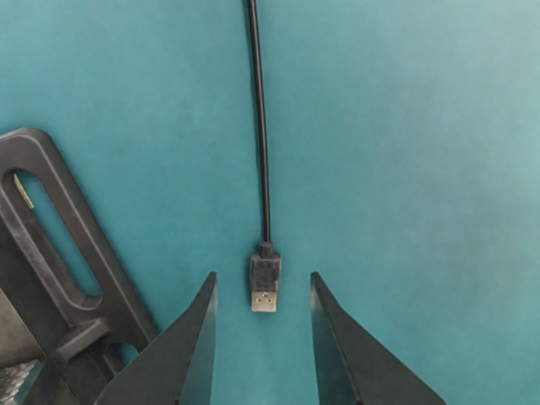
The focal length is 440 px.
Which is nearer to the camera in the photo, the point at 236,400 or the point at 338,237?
the point at 338,237

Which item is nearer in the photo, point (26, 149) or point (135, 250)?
point (26, 149)

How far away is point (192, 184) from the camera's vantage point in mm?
188

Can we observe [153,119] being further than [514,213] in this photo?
No

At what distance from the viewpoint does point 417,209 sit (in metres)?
0.20

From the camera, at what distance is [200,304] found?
151 millimetres

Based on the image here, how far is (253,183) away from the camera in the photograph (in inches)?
7.41

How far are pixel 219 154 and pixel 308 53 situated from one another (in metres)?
0.05

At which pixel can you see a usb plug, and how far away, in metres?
(261, 297), 0.206 metres

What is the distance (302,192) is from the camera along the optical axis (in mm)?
190

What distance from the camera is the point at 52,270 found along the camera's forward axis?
0.20 meters

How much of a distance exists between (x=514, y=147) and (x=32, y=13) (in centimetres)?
19.7

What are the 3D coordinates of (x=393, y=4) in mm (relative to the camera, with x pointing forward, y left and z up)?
(159, -45, 73)

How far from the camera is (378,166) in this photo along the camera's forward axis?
7.32 inches

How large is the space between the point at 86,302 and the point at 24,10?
12.8 centimetres

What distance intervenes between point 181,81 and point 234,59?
0.02m

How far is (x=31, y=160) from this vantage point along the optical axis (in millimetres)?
172

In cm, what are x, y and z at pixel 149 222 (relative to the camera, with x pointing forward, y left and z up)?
(19.6, 5.4, -0.9)
